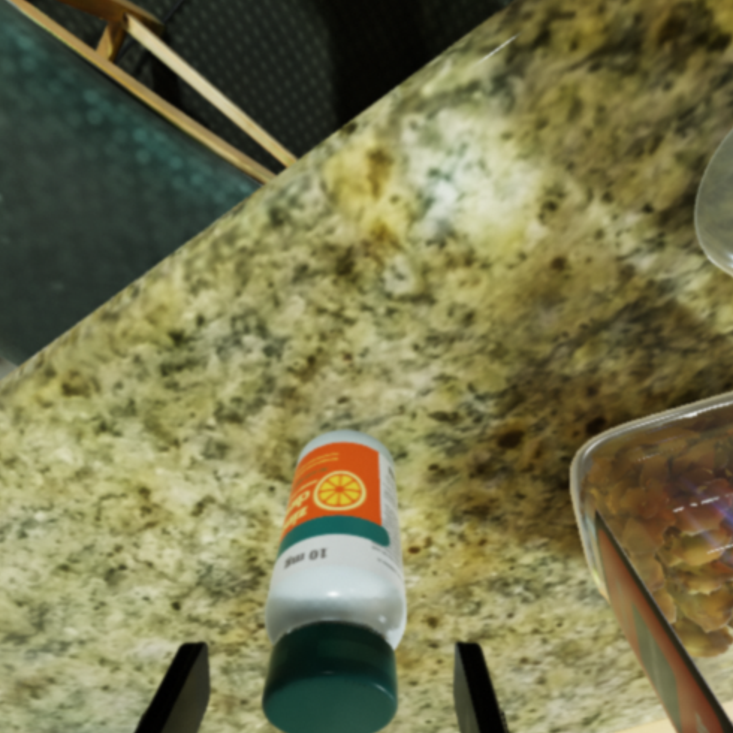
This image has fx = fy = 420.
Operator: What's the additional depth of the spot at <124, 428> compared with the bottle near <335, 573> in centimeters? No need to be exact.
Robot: 7 centimetres.
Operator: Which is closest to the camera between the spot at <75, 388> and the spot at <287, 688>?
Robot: The spot at <287, 688>.
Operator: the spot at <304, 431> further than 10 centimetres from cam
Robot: Yes.
